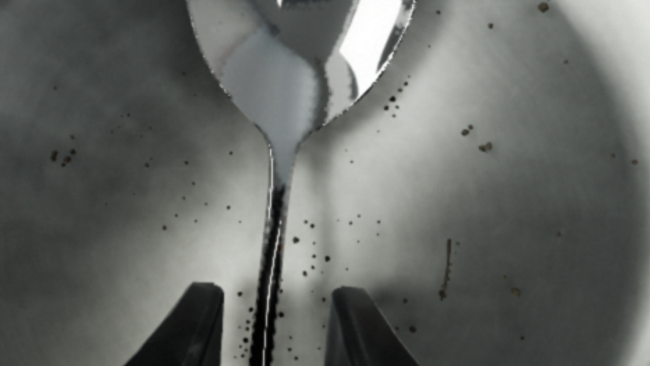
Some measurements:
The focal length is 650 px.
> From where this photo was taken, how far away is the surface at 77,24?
It's roughly 11.7 cm from the lens.
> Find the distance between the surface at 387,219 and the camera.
13.0 cm from the camera.
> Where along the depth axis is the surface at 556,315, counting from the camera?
Roughly 13.7 cm from the viewpoint.
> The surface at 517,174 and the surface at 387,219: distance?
Somewhere around 2.6 cm.
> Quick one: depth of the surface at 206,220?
Depth: 12.8 cm.
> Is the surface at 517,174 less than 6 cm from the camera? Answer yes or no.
no
